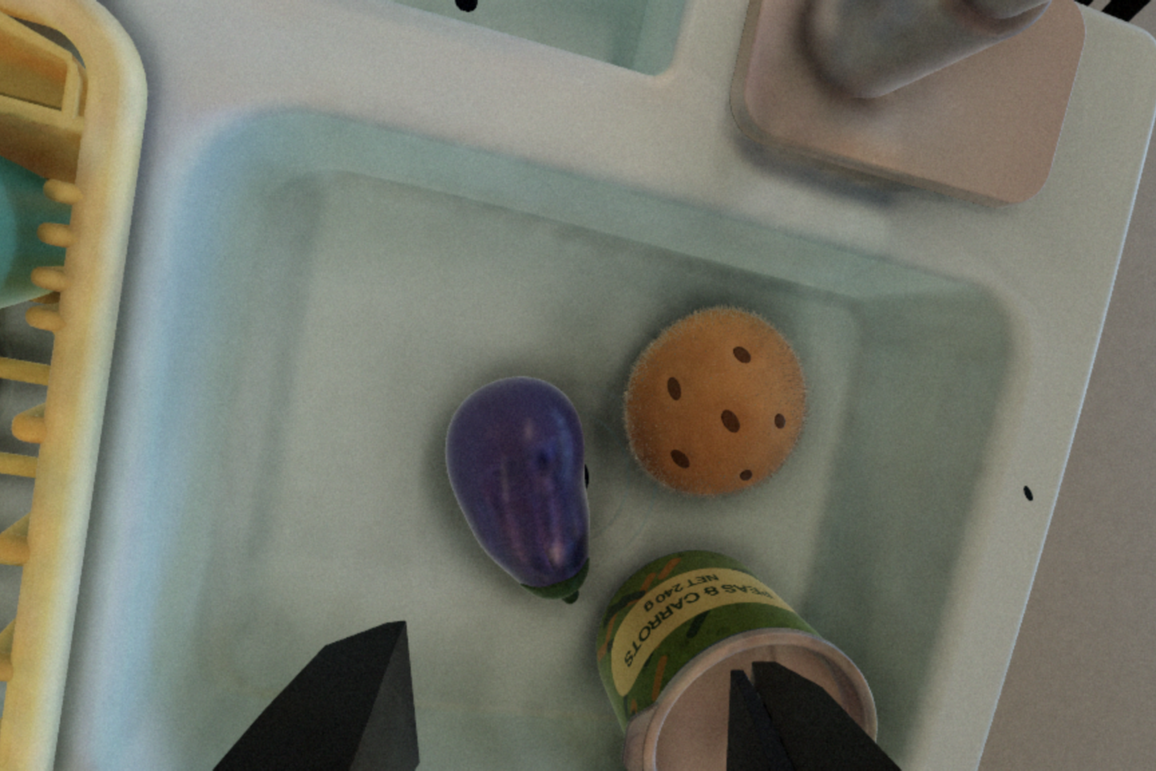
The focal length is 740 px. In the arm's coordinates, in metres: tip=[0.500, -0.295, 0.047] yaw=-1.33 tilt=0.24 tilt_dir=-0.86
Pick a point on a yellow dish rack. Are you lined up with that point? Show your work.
Yellow dish rack: at (47, 105)
Where the gripper would land: (516, 534)
Gap right in the image ≈ -0.103 m
Gap up in the image ≈ 0.107 m
Image right, in the arm's axes = (cos(yaw), sin(yaw)) = (cos(-1.33), sin(-1.33)) = (0.238, -0.971)
Image up, in the arm's axes = (-sin(yaw), cos(yaw)) = (0.971, 0.238)
Move = gap right × image right + gap up × image up = -0.103 × (0.238, -0.971) + 0.107 × (0.971, 0.238) = (0.079, 0.125) m
New position = tip + move = (0.500, -0.295) + (0.079, 0.125) = (0.579, -0.170) m
Length of the move = √(0.079² + 0.125²) = 0.148 m
Lined up (within 0.02 m)? 0.148 ≥ 0.02, so no
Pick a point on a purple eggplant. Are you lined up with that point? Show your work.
Purple eggplant: at (523, 485)
Where the gripper would land: (516, 534)
Gap right in the image ≈ 0.002 m
Gap up in the image ≈ 0.015 m
Image right, in the arm's axes = (cos(yaw), sin(yaw)) = (cos(-1.33), sin(-1.33)) = (0.238, -0.971)
Image up, in the arm's axes = (-sin(yaw), cos(yaw)) = (0.971, 0.238)
Move = gap right × image right + gap up × image up = 0.002 × (0.238, -0.971) + 0.015 × (0.971, 0.238) = (0.015, 0.002) m
New position = tip + move = (0.500, -0.295) + (0.015, 0.002) = (0.515, -0.293) m
Length of the move = √(0.015² + 0.002²) = 0.015 m
Lined up (within 0.02 m)? 0.015 < 0.02, so yes
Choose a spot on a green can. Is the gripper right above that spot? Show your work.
Green can: at (633, 660)
Where the gripper would land: (516, 534)
Gap right in the image ≈ 0.033 m
Gap up in the image ≈ -0.039 m
Image right, in the arm's axes = (cos(yaw), sin(yaw)) = (cos(-1.33), sin(-1.33)) = (0.238, -0.971)
Image up, in the arm's axes = (-sin(yaw), cos(yaw)) = (0.971, 0.238)
Move = gap right × image right + gap up × image up = 0.033 × (0.238, -0.971) + (-0.039) × (0.971, 0.238) = (-0.030, -0.041) m
New position = tip + move = (0.500, -0.295) + (-0.030, -0.041) = (0.470, -0.336) m
Length of the move = √((-0.030)² + (-0.041)²) = 0.051 m
Lined up (within 0.02 m)? 0.051 ≥ 0.02, so no
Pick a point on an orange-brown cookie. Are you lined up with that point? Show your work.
Orange-brown cookie: at (713, 371)
Where the gripper would land: (516, 534)
Gap right in the image ≈ 0.057 m
Gap up in the image ≈ 0.042 m
Image right, in the arm's axes = (cos(yaw), sin(yaw)) = (cos(-1.33), sin(-1.33)) = (0.238, -0.971)
Image up, in the arm's axes = (-sin(yaw), cos(yaw)) = (0.971, 0.238)
Move = gap right × image right + gap up × image up = 0.057 × (0.238, -0.971) + 0.042 × (0.971, 0.238) = (0.054, -0.045) m
New position = tip + move = (0.500, -0.295) + (0.054, -0.045) = (0.554, -0.340) m
Length of the move = √(0.054² + (-0.045)²) = 0.070 m
Lined up (within 0.02 m)? 0.070 ≥ 0.02, so no
